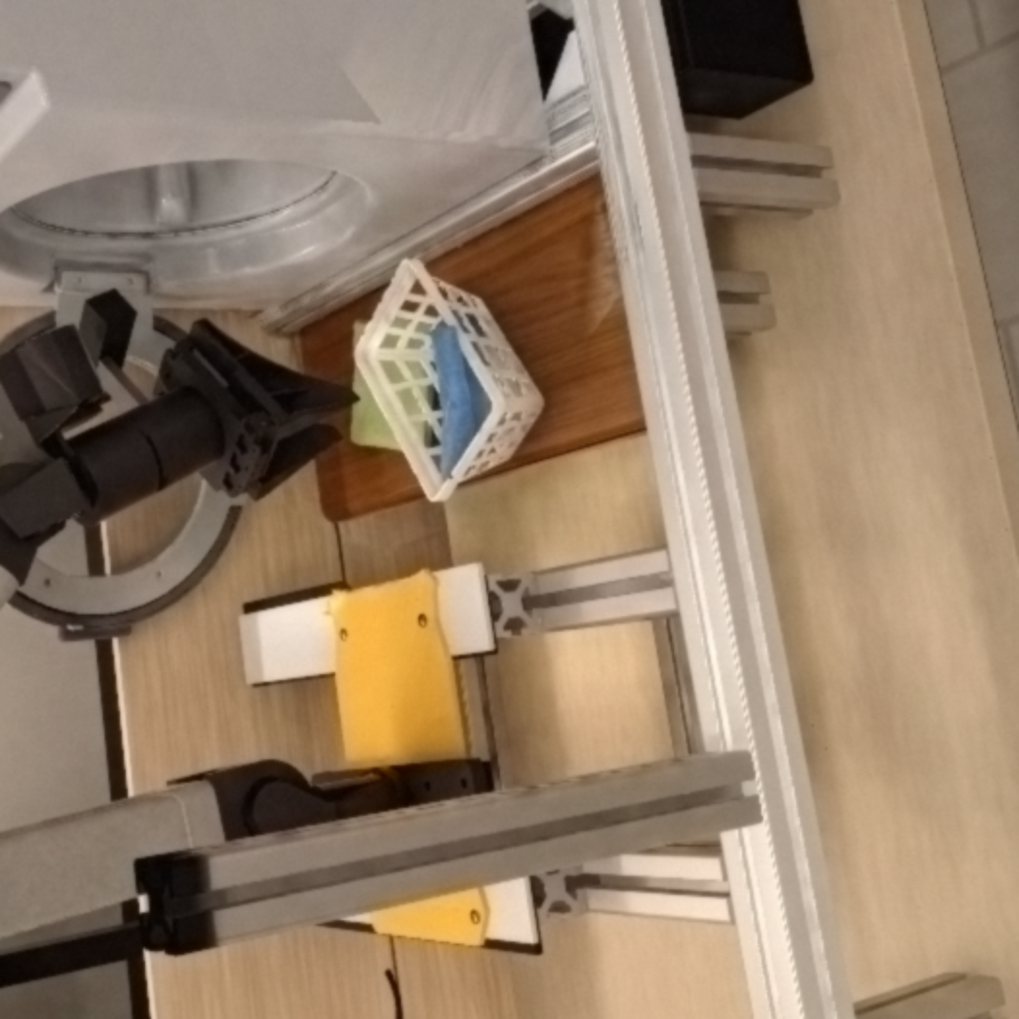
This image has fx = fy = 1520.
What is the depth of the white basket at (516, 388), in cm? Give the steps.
Physical span ≈ 14.9 cm
Edge pixels: (386, 288), (496, 464)
Span in the image = √((496 - 386)² + (464 - 288)²) = 208 px
Distance = focal length × physical span / span in the image = 1520 × 14.9 / 208 = 108.9 cm
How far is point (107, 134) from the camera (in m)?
0.843
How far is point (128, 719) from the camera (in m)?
1.166
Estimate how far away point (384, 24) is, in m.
0.923
